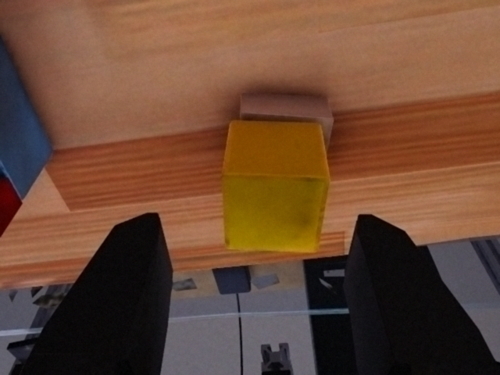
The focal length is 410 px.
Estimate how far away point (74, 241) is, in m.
0.19
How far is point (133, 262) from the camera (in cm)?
8.5
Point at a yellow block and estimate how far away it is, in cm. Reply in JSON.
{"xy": [276, 170], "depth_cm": 11.0}
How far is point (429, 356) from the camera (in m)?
0.07
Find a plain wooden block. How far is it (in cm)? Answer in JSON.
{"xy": [250, 108], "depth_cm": 13.2}
